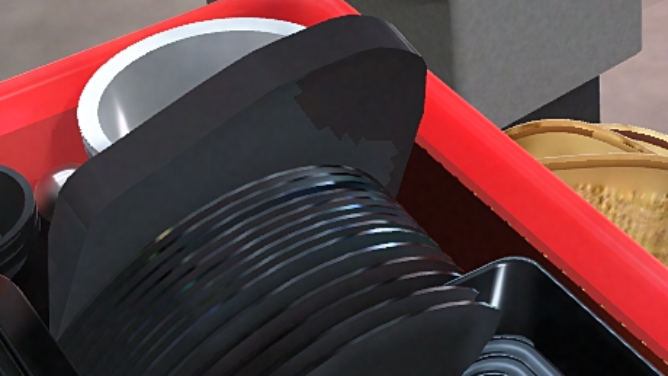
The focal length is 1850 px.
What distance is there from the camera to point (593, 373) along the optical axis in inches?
25.32

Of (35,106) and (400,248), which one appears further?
(35,106)

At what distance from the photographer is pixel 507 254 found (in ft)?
2.398

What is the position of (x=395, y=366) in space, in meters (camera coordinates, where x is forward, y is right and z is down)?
(0.628, 0.021, 0.061)

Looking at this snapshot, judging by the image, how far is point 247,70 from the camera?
0.669m

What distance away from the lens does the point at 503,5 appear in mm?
1163

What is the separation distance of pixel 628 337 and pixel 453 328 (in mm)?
70

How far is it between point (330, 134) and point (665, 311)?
0.140 metres

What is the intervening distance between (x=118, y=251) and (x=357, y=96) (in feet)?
0.351

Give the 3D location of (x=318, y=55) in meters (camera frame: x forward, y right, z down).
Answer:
(0.668, -0.006, -0.048)

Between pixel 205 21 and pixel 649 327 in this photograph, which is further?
pixel 205 21

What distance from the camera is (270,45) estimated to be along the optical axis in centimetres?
67.4

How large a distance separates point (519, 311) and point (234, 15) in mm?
242

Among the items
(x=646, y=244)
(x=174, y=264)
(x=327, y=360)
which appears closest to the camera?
(x=327, y=360)

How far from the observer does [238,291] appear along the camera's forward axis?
64.3cm

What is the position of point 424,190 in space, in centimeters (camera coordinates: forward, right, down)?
(77.8, 3.8, 0.1)

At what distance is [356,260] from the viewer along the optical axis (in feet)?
2.157

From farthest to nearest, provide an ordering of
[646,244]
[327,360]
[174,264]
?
[646,244], [174,264], [327,360]

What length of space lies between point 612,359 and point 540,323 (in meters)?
0.038

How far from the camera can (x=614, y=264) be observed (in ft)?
2.217

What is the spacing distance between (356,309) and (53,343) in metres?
0.104

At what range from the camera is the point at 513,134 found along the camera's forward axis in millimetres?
907
